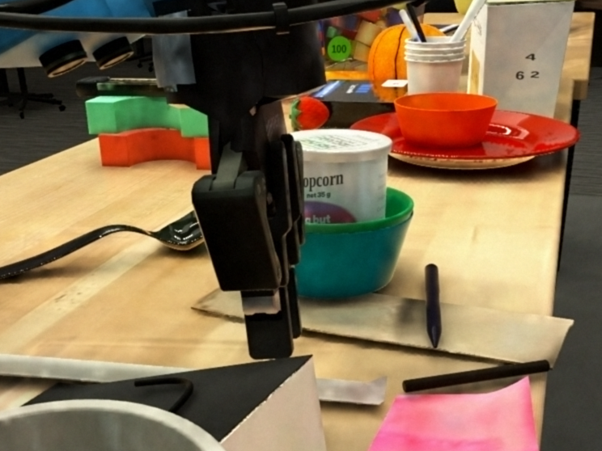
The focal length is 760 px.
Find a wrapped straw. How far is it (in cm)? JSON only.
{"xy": [30, 369], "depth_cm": 42.5}
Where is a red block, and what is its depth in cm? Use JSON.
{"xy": [119, 145], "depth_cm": 86.3}
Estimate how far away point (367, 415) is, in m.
0.389
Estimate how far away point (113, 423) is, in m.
0.184
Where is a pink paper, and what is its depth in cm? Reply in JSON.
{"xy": [406, 427], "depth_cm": 37.7}
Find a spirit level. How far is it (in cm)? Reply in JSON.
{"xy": [131, 86], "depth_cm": 87.5}
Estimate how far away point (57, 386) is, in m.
0.421
